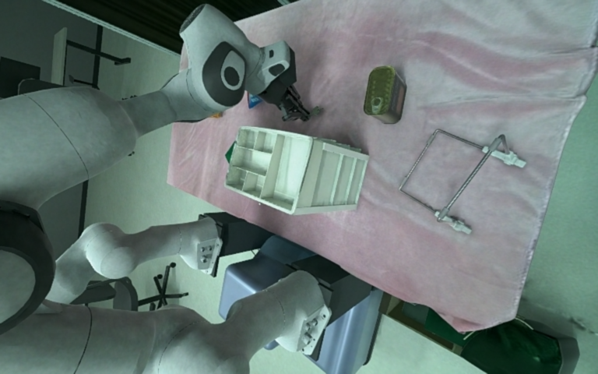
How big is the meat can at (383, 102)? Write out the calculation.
True size ≈ 11.2 cm
Edge pixels: (380, 122), (390, 66)
Apparent size = √((390 − 380)² + (122 − 66)²) = 57 px
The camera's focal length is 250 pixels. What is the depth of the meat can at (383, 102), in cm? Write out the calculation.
Distance from the camera = focal length × true size ÷ apparent size = 250 × 11.2 ÷ 57 = 49.1 cm
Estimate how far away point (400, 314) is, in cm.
105.9
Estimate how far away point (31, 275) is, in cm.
22.4
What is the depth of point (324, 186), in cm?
50.4
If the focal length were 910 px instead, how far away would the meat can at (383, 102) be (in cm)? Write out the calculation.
Distance from the camera = focal length × true size ÷ apparent size = 910 × 11.2 ÷ 57 = 178.8 cm
